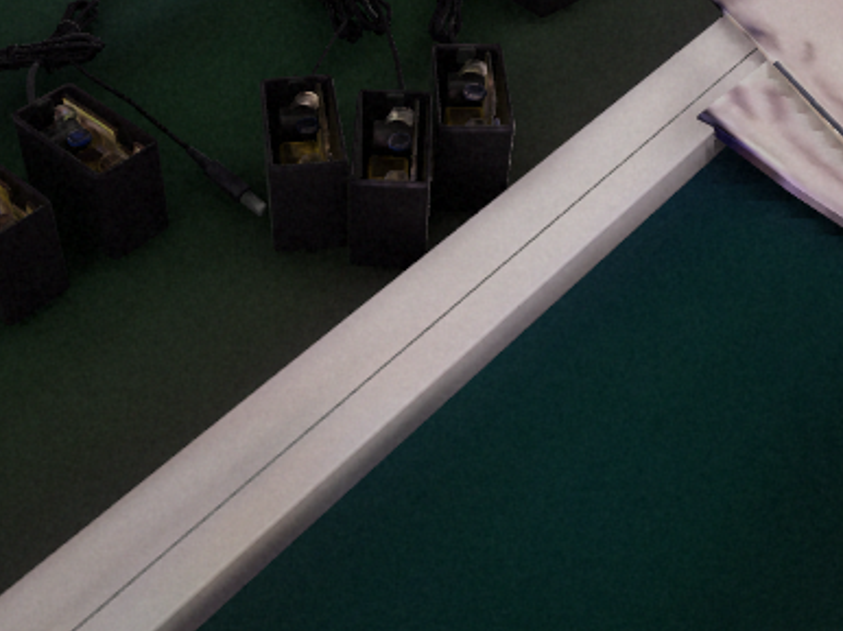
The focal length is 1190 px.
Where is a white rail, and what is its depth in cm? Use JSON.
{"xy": [206, 509], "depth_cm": 32.3}
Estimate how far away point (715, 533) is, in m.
0.334
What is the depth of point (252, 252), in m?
0.418
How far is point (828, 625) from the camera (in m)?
0.314
